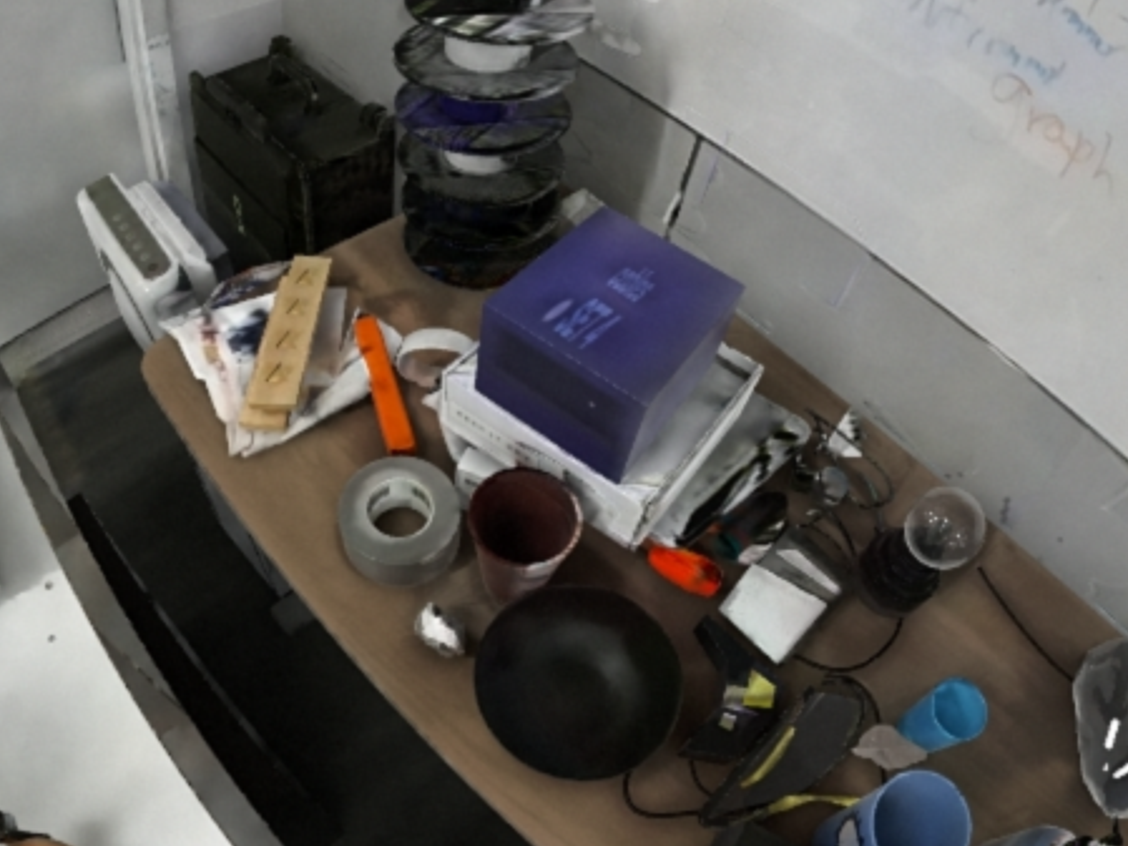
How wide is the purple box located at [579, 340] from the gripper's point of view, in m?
0.178 meters

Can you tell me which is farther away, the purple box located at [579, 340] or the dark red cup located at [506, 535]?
the dark red cup

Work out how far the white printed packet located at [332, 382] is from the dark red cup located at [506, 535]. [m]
0.266 meters

